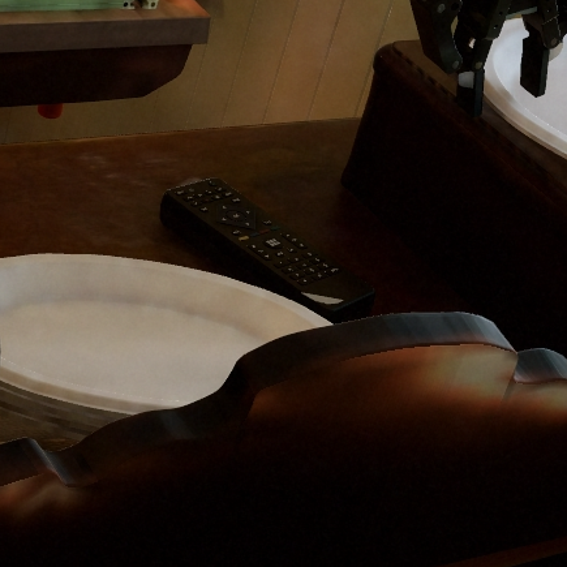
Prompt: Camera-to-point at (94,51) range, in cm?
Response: 153.8 cm

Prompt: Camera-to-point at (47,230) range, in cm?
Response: 114.8 cm

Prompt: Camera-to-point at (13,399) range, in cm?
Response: 85.9 cm

